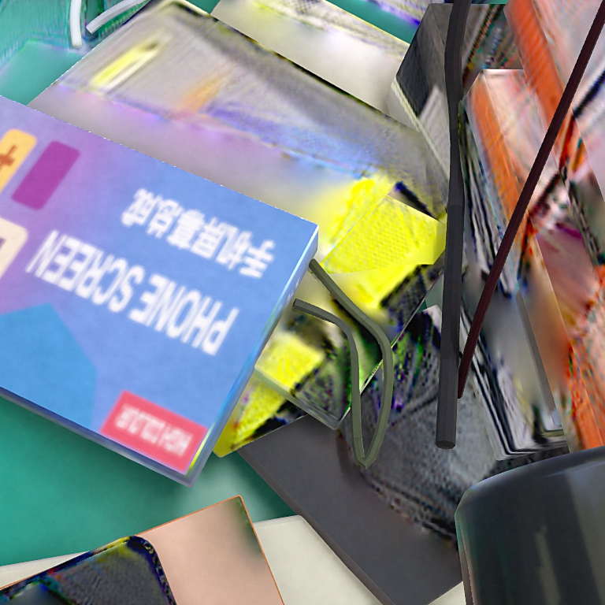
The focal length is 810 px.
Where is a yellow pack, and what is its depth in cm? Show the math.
Pixel: (415, 235)
Edge pixels: (378, 201), (385, 267)
Apparent span = sqrt((385 - 378)**2 + (267 - 201)**2) = 66 px
True span ~ 3.0 cm
Distance from the camera = focal length * true span / apparent span = 810 * 3.0 / 66 = 36.8 cm
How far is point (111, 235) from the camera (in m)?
0.330
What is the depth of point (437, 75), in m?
0.369
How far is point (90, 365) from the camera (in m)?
0.306
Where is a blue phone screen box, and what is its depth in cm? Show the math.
Pixel: (87, 252)
Edge pixels: (56, 423), (163, 161)
Apparent span = sqrt((163 - 56)**2 + (423 - 161)**2) = 283 px
True span ~ 11.8 cm
Distance from the camera = focal length * true span / apparent span = 810 * 11.8 / 283 = 33.8 cm
